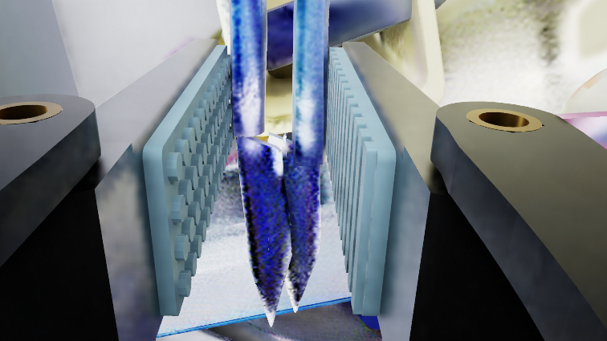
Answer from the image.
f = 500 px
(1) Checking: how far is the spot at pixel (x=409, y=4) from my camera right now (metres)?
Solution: 0.212 m
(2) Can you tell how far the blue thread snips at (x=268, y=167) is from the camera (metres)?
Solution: 0.111 m
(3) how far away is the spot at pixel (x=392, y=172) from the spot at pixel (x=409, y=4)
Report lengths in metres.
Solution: 0.177 m
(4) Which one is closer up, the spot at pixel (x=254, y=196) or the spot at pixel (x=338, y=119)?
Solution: the spot at pixel (x=338, y=119)
